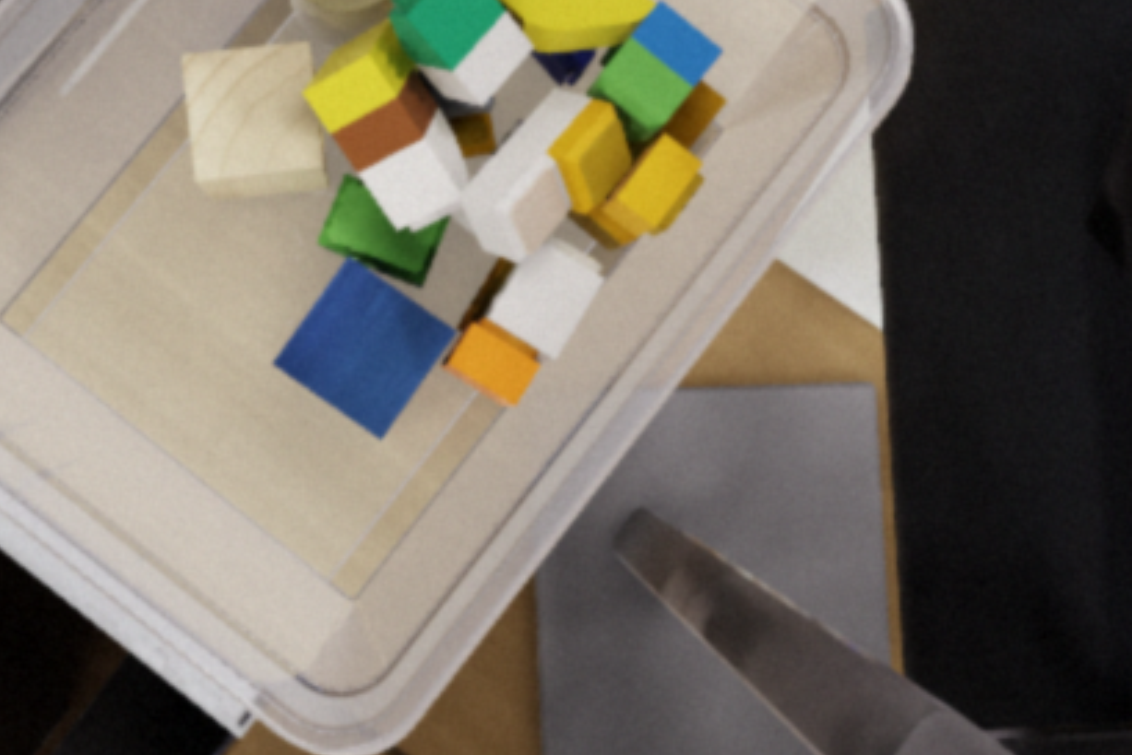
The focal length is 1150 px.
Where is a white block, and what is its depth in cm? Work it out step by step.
Pixel: (530, 297)
Opposite edges: (520, 336), (575, 249)
Span in pixels = √((575 - 520)² + (336 - 249)²) = 103 px
Actual span ≈ 4.2 cm
Depth = focal length × actual span / span in pixels = 1150 × 4.2 / 103 = 46.9 cm
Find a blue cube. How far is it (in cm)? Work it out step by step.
Pixel: (383, 330)
Opposite edges: (310, 310), (420, 387)
Span in pixels = √((420 - 310)² + (387 - 310)²) = 134 px
Actual span ≈ 5.2 cm
Depth = focal length × actual span / span in pixels = 1150 × 5.2 / 134 = 44.6 cm
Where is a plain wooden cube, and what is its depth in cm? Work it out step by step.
Pixel: (233, 103)
Opposite edges: (246, 47), (263, 195)
Span in pixels = √((263 - 246)² + (195 - 47)²) = 149 px
Actual span ≈ 6.4 cm
Depth = focal length × actual span / span in pixels = 1150 × 6.4 / 149 = 49.4 cm
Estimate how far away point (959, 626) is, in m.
0.407
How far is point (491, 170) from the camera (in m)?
0.447
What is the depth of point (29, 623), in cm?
91.5
